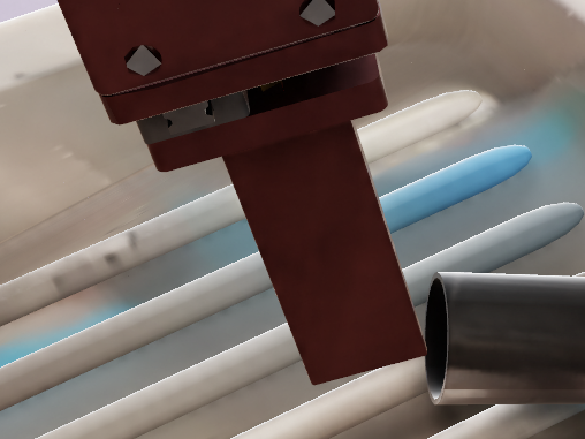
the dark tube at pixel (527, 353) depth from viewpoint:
54 cm
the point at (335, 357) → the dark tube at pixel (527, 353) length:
16 cm
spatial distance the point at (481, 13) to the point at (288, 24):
35 cm
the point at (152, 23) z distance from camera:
31 cm
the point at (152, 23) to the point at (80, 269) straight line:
30 cm
